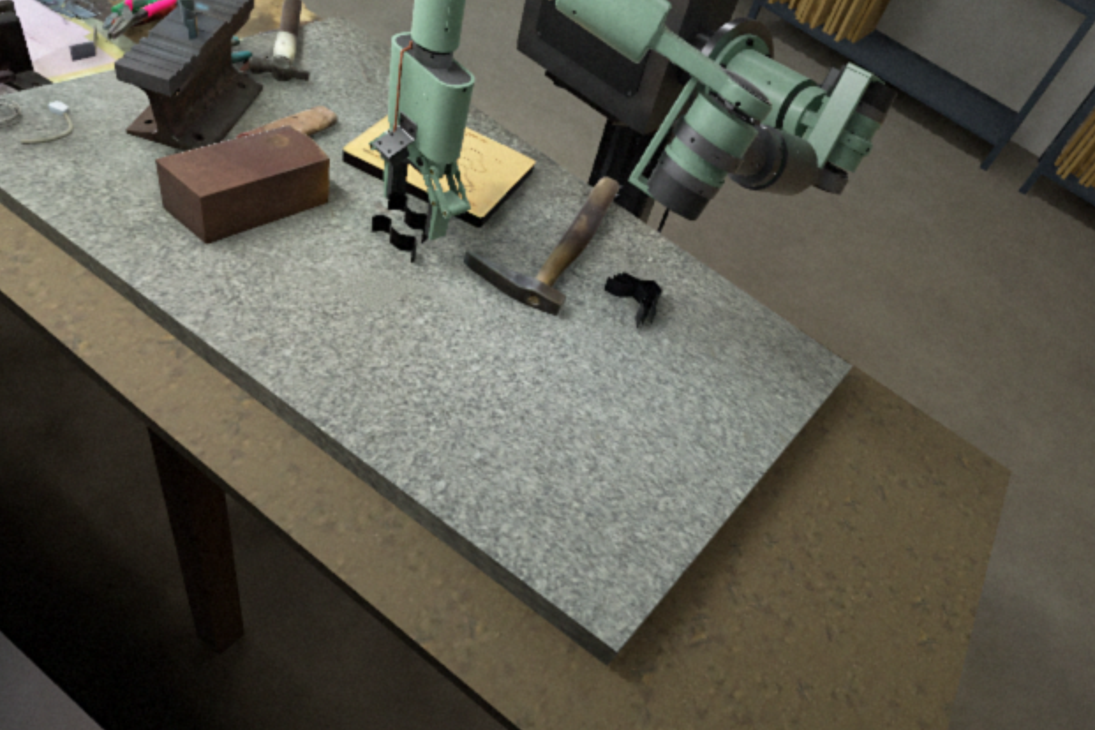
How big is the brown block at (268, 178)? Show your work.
True size ≈ 18.4 cm
Opposite edges: (162, 206), (329, 163)
Size in pixels = √((329 - 162)² + (206 - 163)²) = 172 px
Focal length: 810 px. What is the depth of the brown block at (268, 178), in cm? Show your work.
Distance = focal length × true size / size in pixels = 810 × 18.4 / 172 = 86.7 cm
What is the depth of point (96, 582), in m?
1.529
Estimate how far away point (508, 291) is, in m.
0.980
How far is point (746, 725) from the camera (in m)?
0.766
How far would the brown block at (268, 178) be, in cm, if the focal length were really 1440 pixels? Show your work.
Distance = focal length × true size / size in pixels = 1440 × 18.4 / 172 = 154.0 cm
